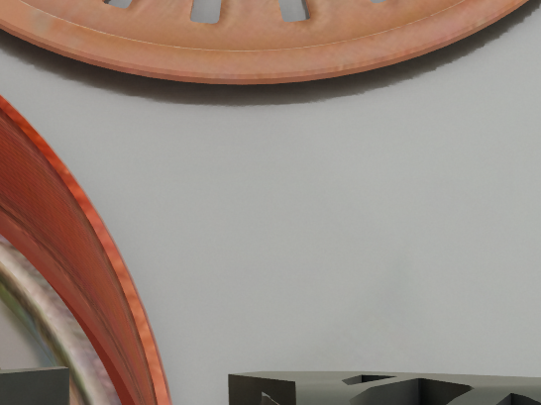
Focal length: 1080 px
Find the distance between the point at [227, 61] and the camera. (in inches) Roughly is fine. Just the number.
7
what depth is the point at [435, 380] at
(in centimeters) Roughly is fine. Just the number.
8
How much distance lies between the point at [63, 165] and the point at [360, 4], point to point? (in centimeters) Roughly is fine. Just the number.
9
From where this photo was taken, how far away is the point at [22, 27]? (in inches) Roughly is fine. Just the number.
7
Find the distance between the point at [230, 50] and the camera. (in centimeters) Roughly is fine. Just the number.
19
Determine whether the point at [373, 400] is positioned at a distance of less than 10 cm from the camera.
yes
